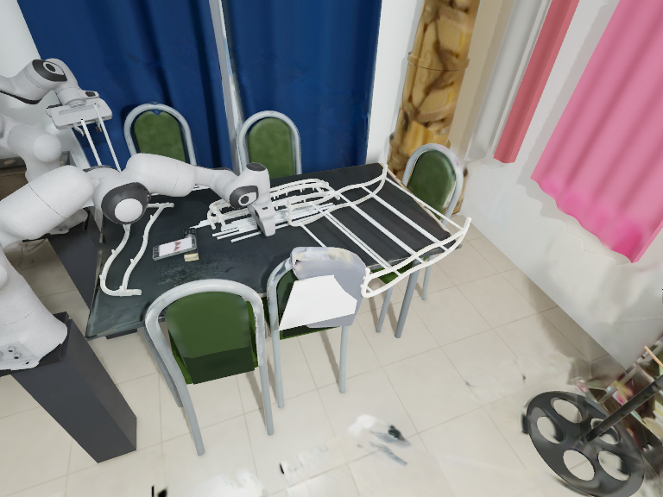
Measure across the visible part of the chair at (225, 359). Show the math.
Real span: about 31.5 cm
Endpoints: (170, 375), (265, 348)
Span in pixels = sqrt((265 - 170)^2 + (375 - 348)^2) = 99 px
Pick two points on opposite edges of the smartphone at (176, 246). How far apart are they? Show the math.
Real span: about 15.8 cm
Endpoints: (152, 253), (195, 242)
Span in pixels = sqrt((195 - 152)^2 + (253 - 242)^2) = 44 px
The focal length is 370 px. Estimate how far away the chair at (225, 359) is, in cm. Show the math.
Distance from the camera = focal length * real span / span in pixels = 370 * 31.5 / 99 = 117.7 cm
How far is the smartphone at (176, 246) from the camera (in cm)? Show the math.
Distance from the camera = focal length * real span / span in pixels = 370 * 15.8 / 44 = 132.9 cm
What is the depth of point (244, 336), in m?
1.201
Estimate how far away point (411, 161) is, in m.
1.841
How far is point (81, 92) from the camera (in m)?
1.413
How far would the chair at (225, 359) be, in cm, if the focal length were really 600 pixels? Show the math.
Distance from the camera = focal length * real span / span in pixels = 600 * 31.5 / 99 = 190.9 cm
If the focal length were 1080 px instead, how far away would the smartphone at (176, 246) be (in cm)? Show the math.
Distance from the camera = focal length * real span / span in pixels = 1080 * 15.8 / 44 = 387.8 cm
